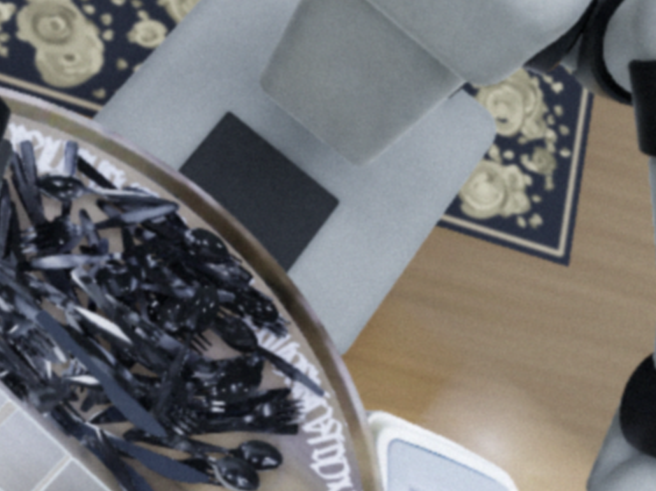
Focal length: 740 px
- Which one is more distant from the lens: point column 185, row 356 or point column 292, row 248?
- Point column 292, row 248.
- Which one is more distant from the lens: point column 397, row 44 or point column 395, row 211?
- Point column 395, row 211.
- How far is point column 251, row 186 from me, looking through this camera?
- 100.1cm.
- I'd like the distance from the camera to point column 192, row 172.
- 97.7cm.
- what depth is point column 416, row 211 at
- 108.2cm.
